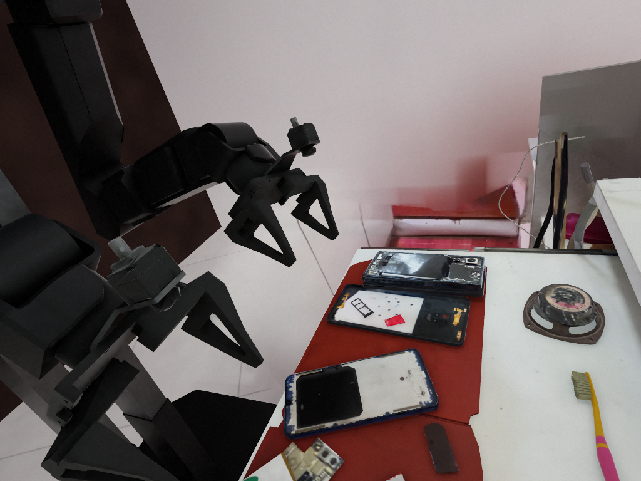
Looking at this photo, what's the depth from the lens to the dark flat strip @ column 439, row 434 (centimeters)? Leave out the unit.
33.4

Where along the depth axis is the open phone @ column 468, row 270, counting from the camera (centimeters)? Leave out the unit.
49.9

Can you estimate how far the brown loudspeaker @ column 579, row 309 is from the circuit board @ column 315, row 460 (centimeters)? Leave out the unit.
32.2

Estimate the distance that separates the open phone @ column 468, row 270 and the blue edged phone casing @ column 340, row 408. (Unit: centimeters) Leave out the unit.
26.2

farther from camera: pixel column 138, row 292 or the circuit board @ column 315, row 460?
circuit board @ column 315, row 460

